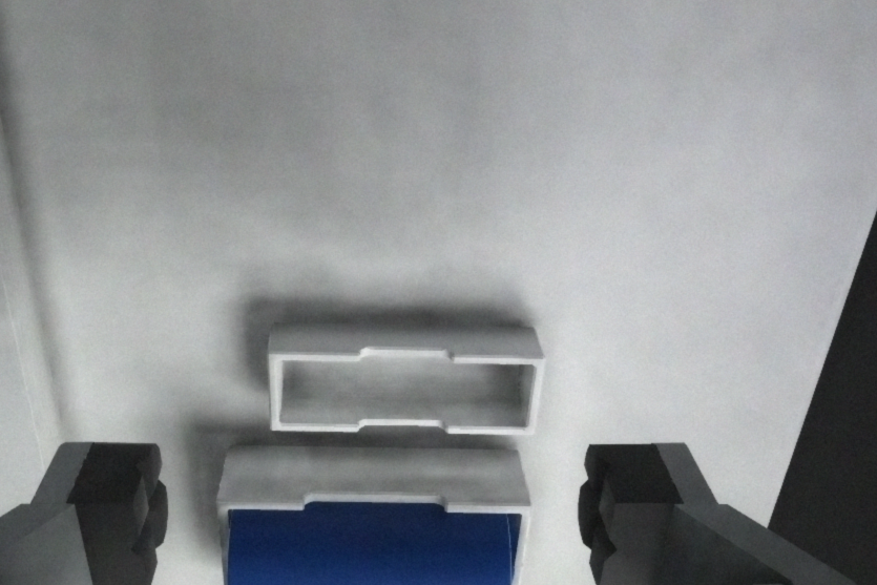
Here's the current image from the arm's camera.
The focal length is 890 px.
Query: How far laterally do the gripper fingers have to travel to be aligned with the spot at pixel (56,4) (cm)?
Result: Left by 5.4 cm
Query: How far in front of the tool tip does the spot at pixel (56,4) sit along the gripper's axis, ignoring sideways offset (cm)?
Result: Roughly 4.8 cm
